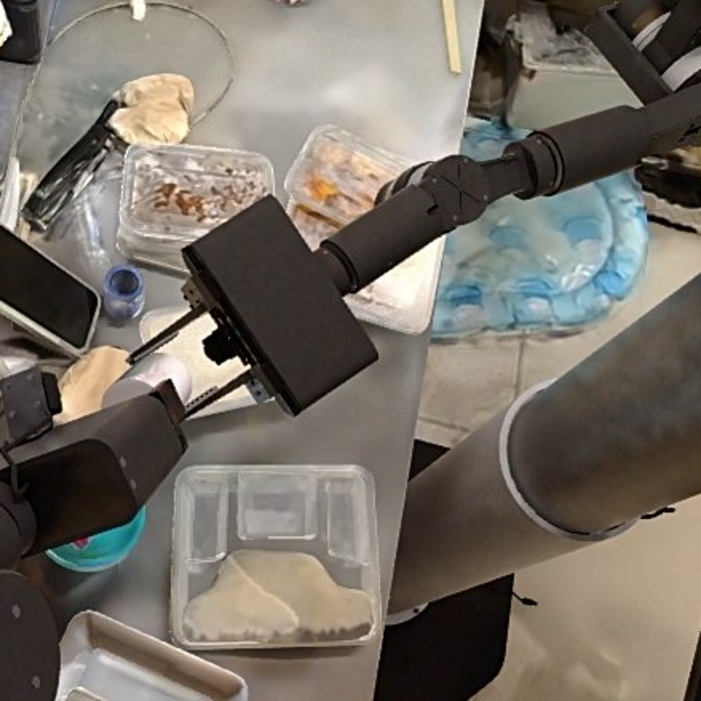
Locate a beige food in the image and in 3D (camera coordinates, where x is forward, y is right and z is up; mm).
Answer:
(241, 583), at (922, -105, -226)

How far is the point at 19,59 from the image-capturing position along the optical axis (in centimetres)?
108.1

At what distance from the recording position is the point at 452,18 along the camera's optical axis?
1.26m

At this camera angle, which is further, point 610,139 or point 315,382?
point 610,139

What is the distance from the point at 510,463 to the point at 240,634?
0.33 meters

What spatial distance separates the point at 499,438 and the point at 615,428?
0.22 metres

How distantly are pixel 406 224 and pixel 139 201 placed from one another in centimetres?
37.9

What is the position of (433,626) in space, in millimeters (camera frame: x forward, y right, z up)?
(1729, 150, -500)

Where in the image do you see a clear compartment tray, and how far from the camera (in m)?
[229, 522], 0.963 m

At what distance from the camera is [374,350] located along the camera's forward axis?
706 mm

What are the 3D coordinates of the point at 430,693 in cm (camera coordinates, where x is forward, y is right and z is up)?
(168.6, 14.0, -60.6)

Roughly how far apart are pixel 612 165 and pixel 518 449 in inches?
11.73

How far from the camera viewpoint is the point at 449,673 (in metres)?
1.71

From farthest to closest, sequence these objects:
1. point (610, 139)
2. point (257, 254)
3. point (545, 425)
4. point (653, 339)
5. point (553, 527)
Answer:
point (553, 527)
point (545, 425)
point (610, 139)
point (653, 339)
point (257, 254)

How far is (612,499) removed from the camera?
88.5 cm

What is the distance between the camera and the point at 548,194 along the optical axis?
0.87 meters

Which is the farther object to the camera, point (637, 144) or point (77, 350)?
point (77, 350)

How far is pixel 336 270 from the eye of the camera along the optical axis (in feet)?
2.32

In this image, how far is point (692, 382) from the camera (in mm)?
706
